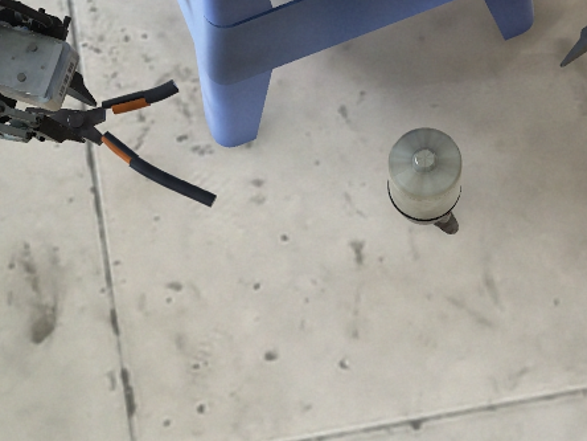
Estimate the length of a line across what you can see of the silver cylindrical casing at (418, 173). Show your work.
Actual size ≈ 5.6 cm
Edges: (389, 173), (461, 173)
Size in the image = 461 - 389 = 72 px
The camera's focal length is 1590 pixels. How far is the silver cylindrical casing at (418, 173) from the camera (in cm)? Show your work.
Depth = focal length · actual size / size in the image = 1590 · 5.6 / 72 = 123.7 cm
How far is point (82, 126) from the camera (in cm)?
114.3
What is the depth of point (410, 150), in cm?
124.2
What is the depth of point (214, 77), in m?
1.254
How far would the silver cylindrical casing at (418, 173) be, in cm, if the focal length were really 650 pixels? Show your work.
Depth = focal length · actual size / size in the image = 650 · 5.6 / 72 = 50.6 cm
